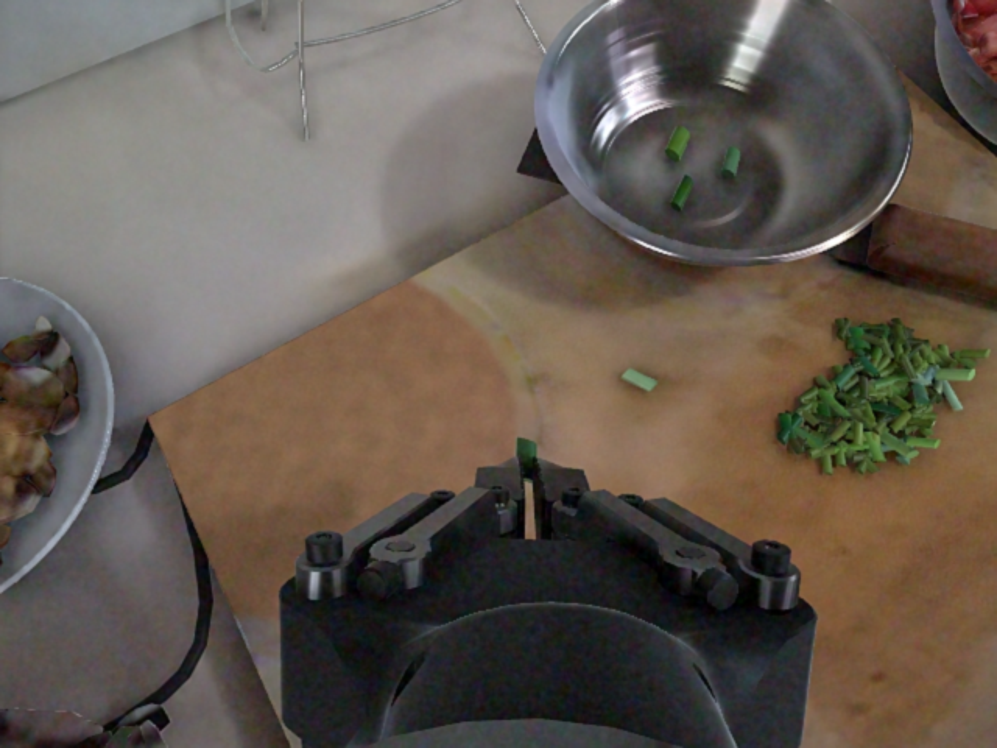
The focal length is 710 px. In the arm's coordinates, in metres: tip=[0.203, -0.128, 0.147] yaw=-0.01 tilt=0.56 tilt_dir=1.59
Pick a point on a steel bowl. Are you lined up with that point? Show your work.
Steel bowl: at (795, 164)
Spot straight below the gripper: (523, 507)
Offset right in the image ≈ 0.138 m
Offset up in the image ≈ 0.175 m
Image right, in the arm's axes = (cos(yaw), sin(yaw)) = (cos(-0.01), sin(-0.01)) = (1.000, -0.010)
Image up, in the arm's axes = (-sin(yaw), cos(yaw)) = (0.010, 1.000)
Move = offset right · image right + offset up · image up = 0.138 · (1.000, -0.010) + 0.175 · (0.010, 1.000) = (0.140, 0.174) m
Target = tip + move = (0.203, -0.128) + (0.140, 0.174) = (0.343, 0.046) m
Distance to move = √(0.140² + 0.174²) = 0.223 m
Lined up (within 0.02 m)? 0.223 ≥ 0.02, so no
